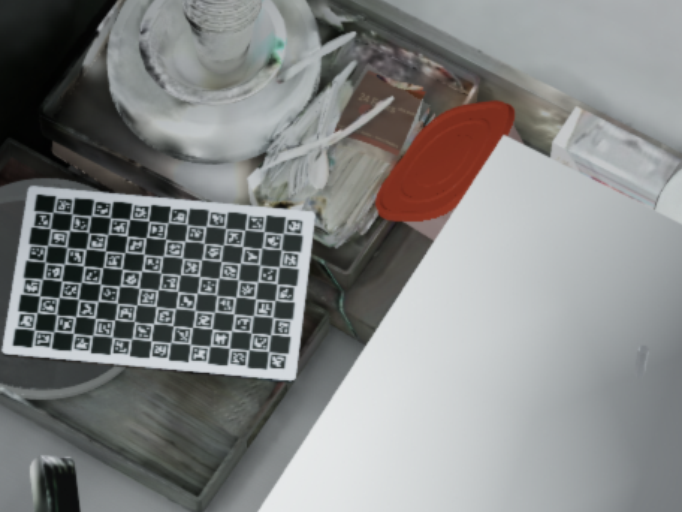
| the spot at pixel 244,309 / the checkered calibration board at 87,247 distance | 0.18 meters |
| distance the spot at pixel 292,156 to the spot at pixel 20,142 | 0.30 meters |
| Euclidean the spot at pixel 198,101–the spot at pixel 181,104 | 0.05 meters |
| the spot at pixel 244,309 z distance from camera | 4.12 meters |
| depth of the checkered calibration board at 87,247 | 4.15 meters |
